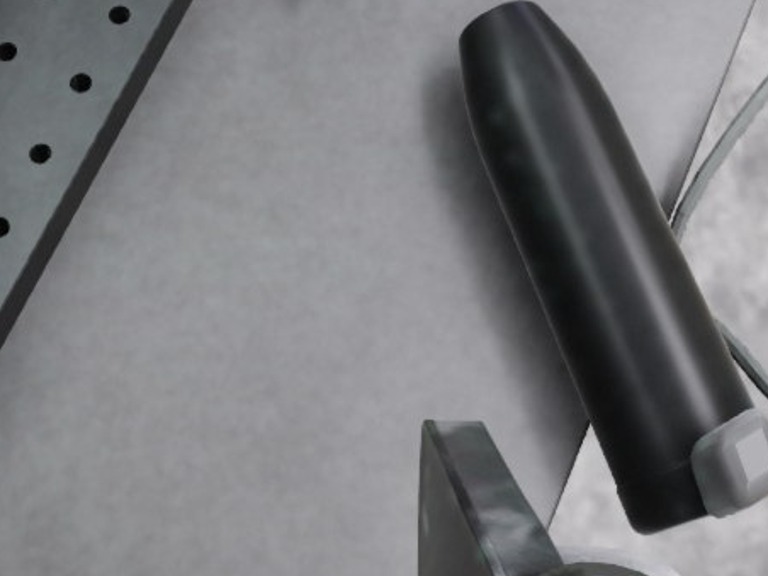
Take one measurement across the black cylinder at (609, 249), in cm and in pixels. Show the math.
Actual size ~ 14.9 cm
Opposite edges: (509, 1), (718, 518)
Apparent size = sqrt((718 - 509)**2 + (518 - 1)**2) = 558 px
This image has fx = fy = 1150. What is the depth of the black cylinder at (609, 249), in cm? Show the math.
Depth = focal length * actual size / apparent size = 1150 * 14.9 / 558 = 30.7 cm
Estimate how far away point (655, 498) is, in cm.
28.3
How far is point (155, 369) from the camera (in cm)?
33.1
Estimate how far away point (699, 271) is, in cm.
134.3
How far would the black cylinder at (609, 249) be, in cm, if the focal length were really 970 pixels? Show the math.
Depth = focal length * actual size / apparent size = 970 * 14.9 / 558 = 25.9 cm
